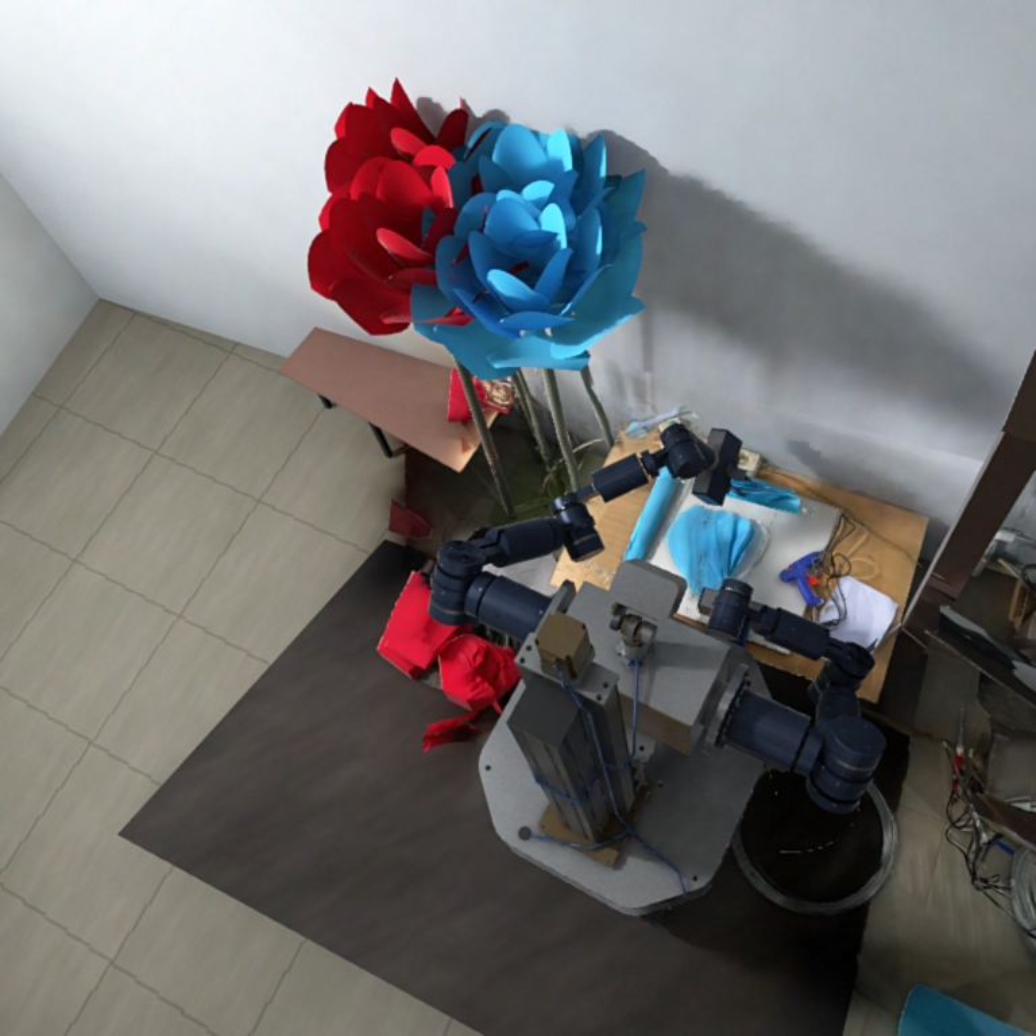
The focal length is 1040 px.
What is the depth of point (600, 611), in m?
1.897
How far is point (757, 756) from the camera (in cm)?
184.6
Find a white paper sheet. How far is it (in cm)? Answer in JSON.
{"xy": [865, 611], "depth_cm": 239.5}
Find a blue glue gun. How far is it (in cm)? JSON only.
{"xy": [801, 575], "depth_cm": 242.9}
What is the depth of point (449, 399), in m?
2.784
